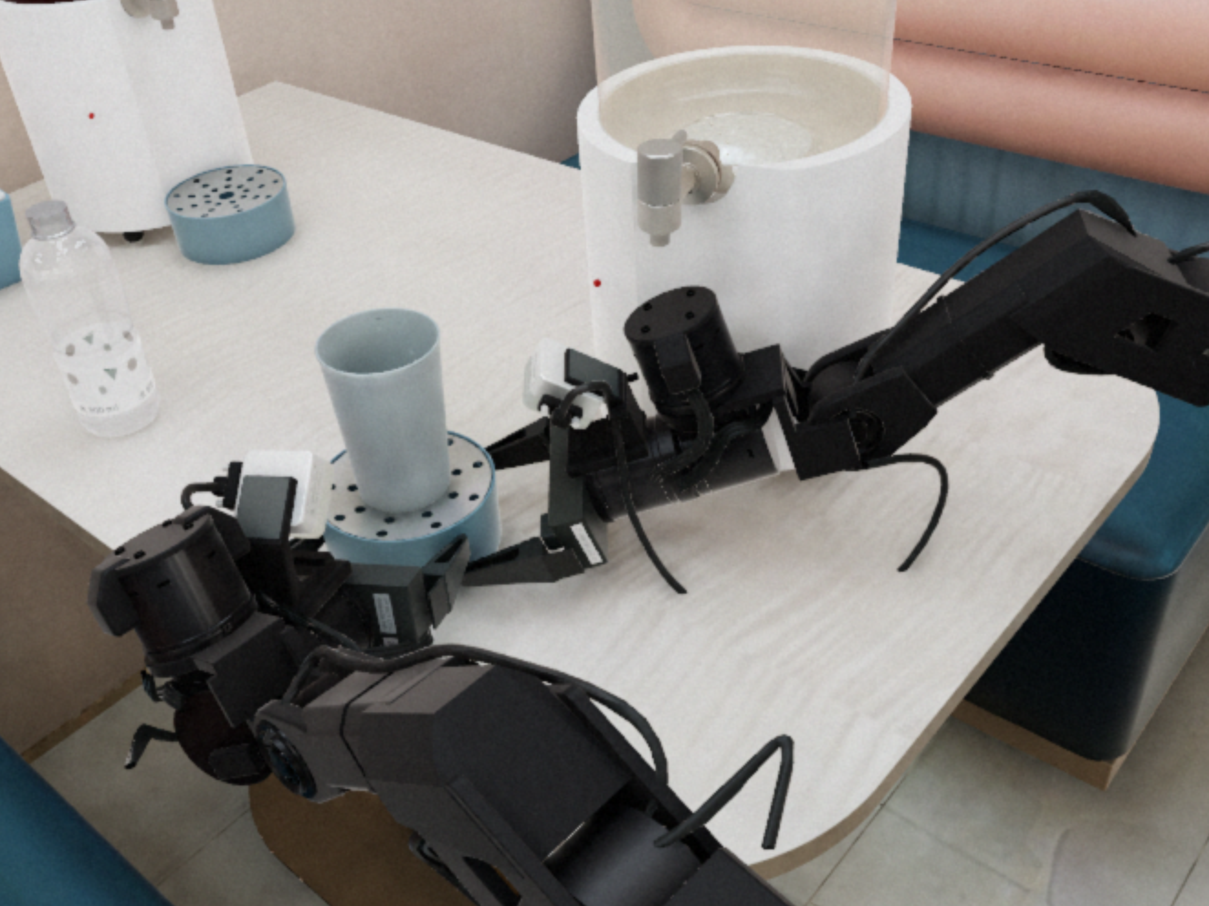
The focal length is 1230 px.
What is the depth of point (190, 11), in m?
1.16
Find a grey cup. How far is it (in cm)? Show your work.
Pixel: (388, 393)
Edges: (374, 308), (390, 511)
Size in pixels = √((390 − 374)² + (511 − 308)²) = 204 px
Actual size ≈ 12.6 cm
Depth = focal length × actual size / size in pixels = 1230 × 12.6 / 204 = 76.0 cm
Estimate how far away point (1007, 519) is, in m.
0.80
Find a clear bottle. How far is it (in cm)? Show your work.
Pixel: (108, 340)
Edges: (56, 239), (129, 434)
Size in pixels = √((129 − 56)² + (434 − 239)²) = 208 px
Actual size ≈ 16.1 cm
Depth = focal length × actual size / size in pixels = 1230 × 16.1 / 208 = 95.2 cm
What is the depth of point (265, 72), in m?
1.56
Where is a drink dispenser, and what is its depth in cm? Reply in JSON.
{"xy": [128, 75], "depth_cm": 113.0}
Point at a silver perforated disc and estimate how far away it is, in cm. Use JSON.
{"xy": [364, 526], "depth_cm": 76.3}
